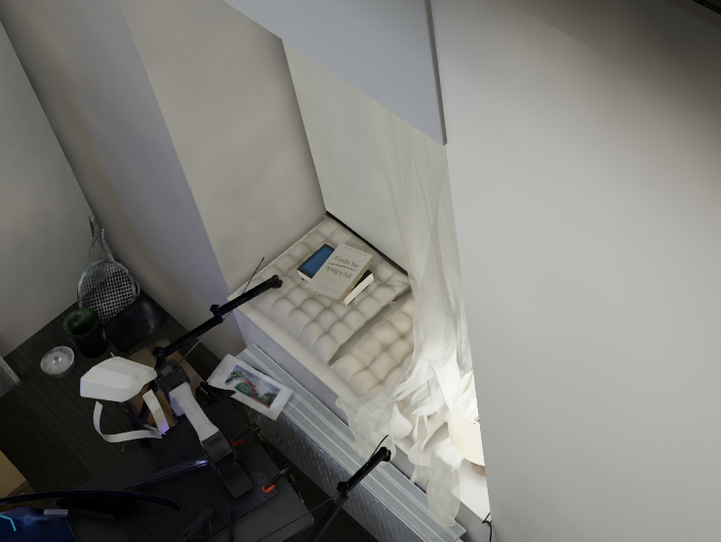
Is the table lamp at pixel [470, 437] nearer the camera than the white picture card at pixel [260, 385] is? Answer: yes
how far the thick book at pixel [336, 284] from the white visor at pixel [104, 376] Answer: 0.84 meters
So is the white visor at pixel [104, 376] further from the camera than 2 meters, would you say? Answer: yes
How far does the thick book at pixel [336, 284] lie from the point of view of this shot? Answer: 4.19 meters
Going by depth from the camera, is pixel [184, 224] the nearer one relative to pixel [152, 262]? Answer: yes
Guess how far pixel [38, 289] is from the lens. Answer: 5.24 meters
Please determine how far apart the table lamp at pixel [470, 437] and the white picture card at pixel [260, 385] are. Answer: 1.03 meters
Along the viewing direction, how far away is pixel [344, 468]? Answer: 4.15 meters
